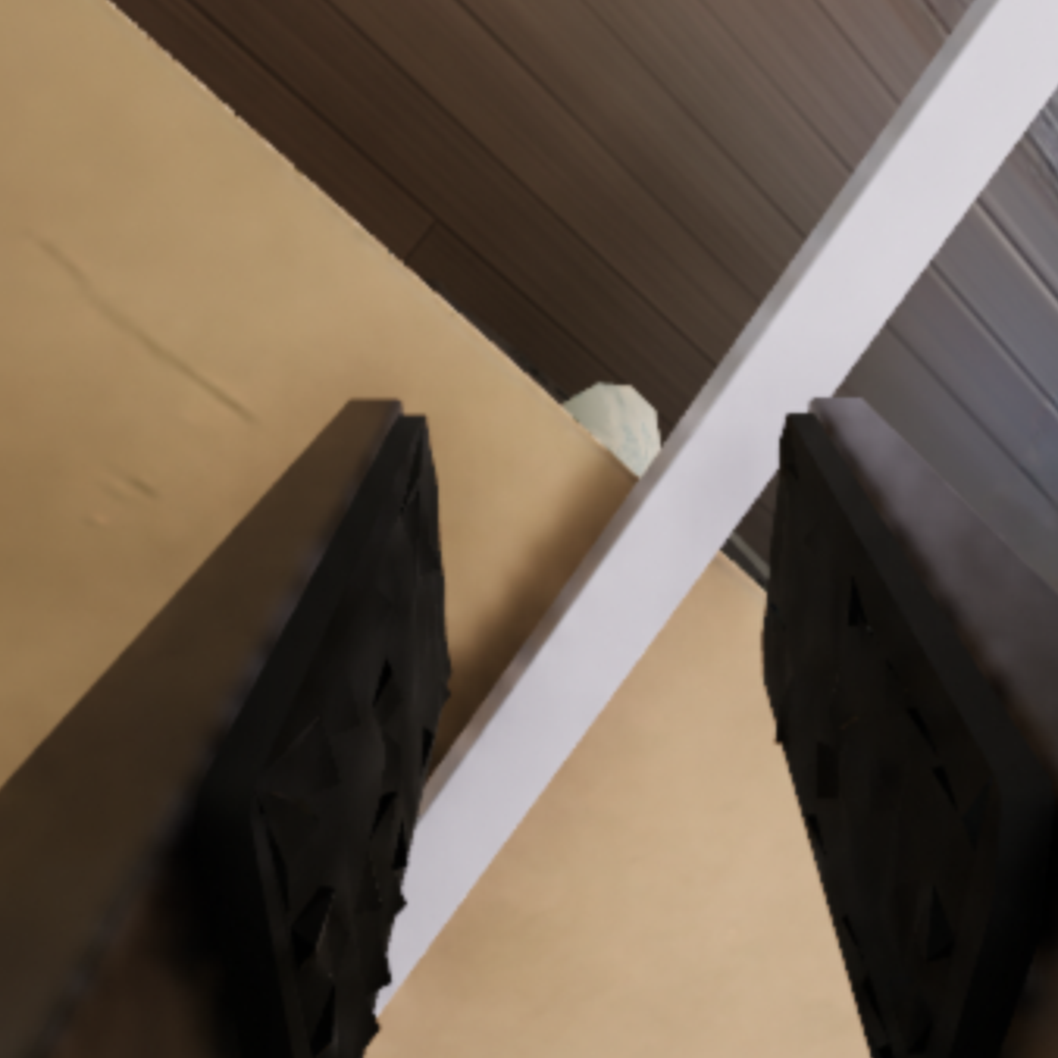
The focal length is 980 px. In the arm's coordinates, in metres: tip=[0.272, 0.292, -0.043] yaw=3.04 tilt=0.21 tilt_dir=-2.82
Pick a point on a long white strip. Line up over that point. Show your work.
Long white strip: pixel (849, 295)
Spot straight below the gripper: (555, 463)
Offset right in the image ≈ 0.029 m
Offset up in the image ≈ 0.017 m
Image right, in the arm's axes = (cos(yaw), sin(yaw)) = (cos(3.04), sin(3.04)) = (-0.995, 0.101)
Image up, in the arm's axes = (-sin(yaw), cos(yaw)) = (-0.101, -0.995)
Move = offset right × image right + offset up × image up = 0.029 × (-0.995, 0.101) + 0.017 × (-0.101, -0.995) = (-0.031, -0.014) m
Goal = tip + move = (0.272, 0.292) + (-0.031, -0.014) = (0.241, 0.278) m
Length of the move = √((-0.031)² + (-0.014)²) = 0.034 m
Lined up already (within 0.02 m)? 0.034 ≥ 0.02, so no
